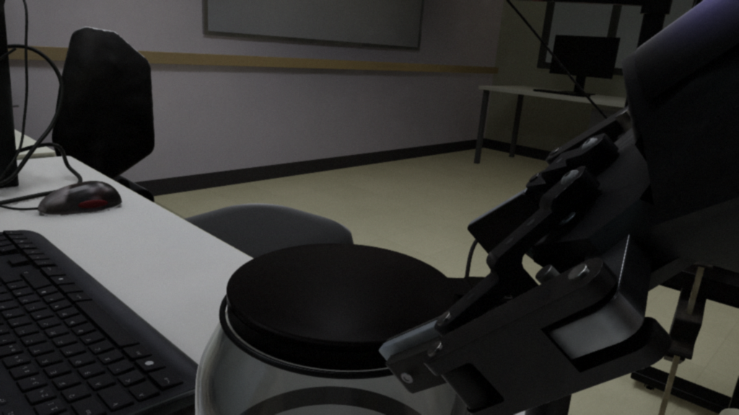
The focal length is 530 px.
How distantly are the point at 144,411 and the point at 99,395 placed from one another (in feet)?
0.122

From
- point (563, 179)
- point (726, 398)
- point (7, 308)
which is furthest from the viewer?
point (726, 398)

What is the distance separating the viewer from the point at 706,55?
0.400 ft

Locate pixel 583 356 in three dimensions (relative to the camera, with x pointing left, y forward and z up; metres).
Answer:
(-0.053, 0.131, -0.037)

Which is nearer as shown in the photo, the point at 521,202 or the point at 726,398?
the point at 521,202

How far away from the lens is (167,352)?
1.469ft

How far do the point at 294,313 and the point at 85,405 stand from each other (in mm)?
227

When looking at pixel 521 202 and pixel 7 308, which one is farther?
pixel 7 308

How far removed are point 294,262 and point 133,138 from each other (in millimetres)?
1275

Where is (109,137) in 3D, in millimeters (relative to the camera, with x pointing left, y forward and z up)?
(668, 1360, 181)

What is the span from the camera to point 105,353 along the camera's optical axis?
1.414 ft

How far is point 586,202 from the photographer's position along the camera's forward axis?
0.163 m

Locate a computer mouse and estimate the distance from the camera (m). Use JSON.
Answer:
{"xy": [71, 197], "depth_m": 0.806}

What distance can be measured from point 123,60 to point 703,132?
56.49 inches

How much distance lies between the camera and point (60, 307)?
1.626 feet

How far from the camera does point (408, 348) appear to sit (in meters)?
0.190

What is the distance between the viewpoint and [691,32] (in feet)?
0.422

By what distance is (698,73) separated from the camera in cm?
12.3
